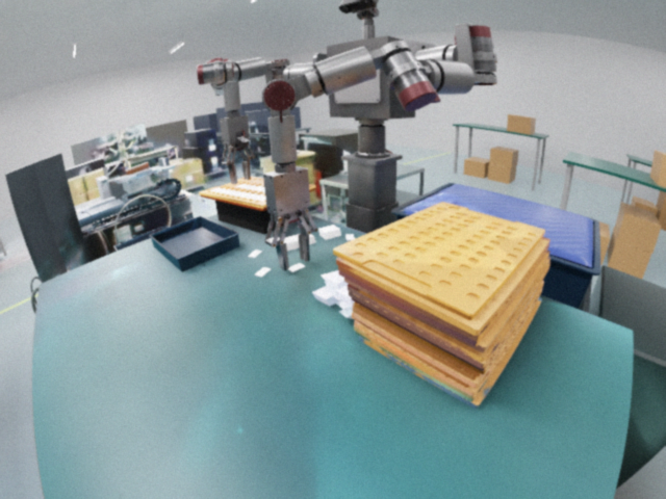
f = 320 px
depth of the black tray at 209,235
Approx. 0.894 m

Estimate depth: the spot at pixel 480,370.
Approx. 0.326 m

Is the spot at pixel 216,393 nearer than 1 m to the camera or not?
Yes

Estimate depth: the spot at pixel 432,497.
Approx. 0.252 m

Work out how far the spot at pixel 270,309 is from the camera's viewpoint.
Approx. 0.573 m

